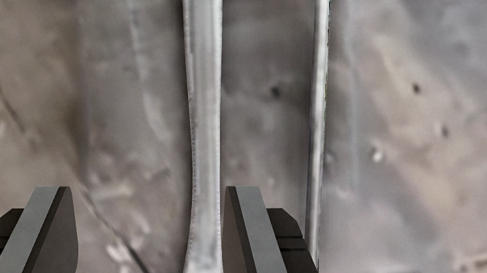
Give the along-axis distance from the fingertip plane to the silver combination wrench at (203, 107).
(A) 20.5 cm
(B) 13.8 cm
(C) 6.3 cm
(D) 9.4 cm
D
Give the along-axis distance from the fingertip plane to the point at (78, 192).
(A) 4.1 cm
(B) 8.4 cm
B
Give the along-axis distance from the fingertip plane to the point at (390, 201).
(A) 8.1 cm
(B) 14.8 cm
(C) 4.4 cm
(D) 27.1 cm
A
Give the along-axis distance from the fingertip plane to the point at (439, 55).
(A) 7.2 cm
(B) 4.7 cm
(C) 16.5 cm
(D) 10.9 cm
D
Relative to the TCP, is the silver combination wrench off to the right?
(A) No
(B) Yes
B
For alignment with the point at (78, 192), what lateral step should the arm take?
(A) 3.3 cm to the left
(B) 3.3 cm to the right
A
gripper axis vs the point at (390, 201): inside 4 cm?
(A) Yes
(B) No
B
